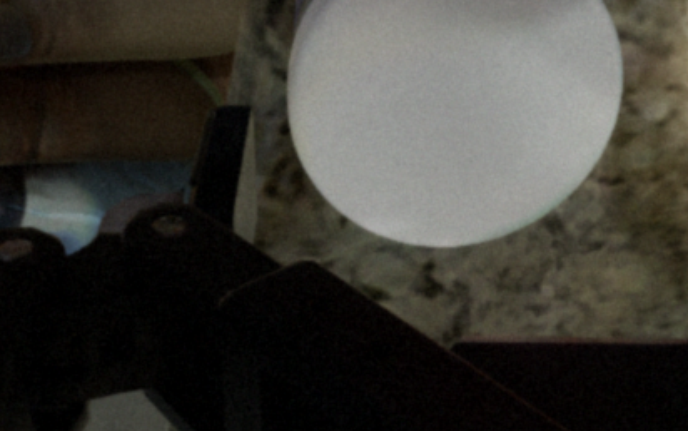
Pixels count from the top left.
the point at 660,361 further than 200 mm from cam nope
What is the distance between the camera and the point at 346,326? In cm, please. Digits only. 8.9
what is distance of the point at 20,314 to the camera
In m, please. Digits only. 0.098
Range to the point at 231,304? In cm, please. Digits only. 9.4
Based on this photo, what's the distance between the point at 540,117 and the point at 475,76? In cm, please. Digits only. 1.6
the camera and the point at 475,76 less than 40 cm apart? yep
